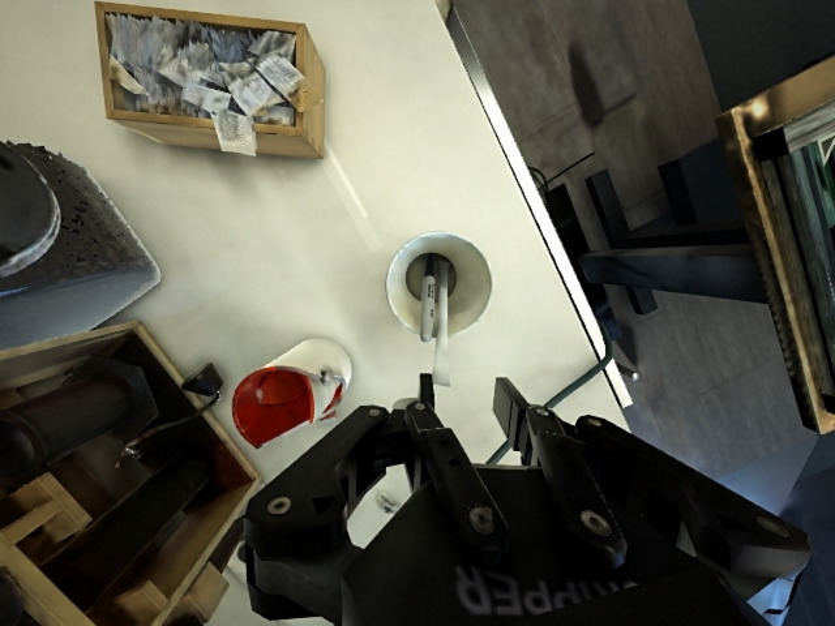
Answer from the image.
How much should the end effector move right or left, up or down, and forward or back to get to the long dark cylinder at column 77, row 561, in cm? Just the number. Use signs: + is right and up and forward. [-30.3, -16.7, 4.0]
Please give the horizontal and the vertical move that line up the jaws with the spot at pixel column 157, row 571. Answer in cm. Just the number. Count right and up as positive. [-29.8, -24.7]
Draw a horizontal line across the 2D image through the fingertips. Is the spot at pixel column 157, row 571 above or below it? below
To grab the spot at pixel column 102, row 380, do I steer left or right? left
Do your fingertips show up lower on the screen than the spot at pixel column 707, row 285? yes
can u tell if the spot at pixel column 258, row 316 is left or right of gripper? left
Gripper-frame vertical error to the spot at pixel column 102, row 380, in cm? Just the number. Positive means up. -5.3
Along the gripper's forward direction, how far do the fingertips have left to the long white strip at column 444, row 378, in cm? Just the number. 3.5
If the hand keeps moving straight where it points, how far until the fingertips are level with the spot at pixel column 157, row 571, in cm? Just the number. 9.3
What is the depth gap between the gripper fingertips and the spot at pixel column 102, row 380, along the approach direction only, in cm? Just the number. 13.9
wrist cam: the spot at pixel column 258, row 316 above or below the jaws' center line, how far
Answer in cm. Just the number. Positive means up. 0.8
